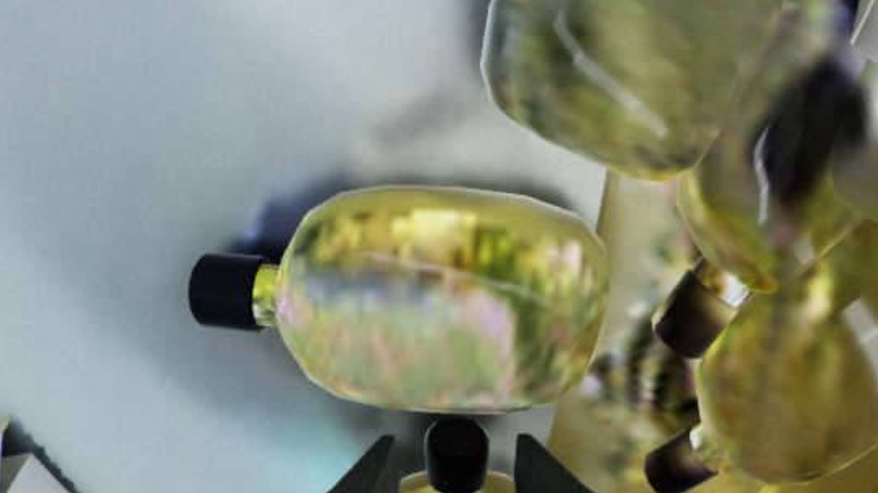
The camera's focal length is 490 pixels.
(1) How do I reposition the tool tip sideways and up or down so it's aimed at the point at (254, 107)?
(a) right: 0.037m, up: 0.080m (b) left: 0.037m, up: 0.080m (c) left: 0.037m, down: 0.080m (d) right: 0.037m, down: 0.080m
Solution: b
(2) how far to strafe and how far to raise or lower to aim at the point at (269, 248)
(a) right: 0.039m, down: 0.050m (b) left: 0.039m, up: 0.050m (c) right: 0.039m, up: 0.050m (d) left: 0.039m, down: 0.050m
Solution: b
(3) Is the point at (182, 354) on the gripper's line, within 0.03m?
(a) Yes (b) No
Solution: b
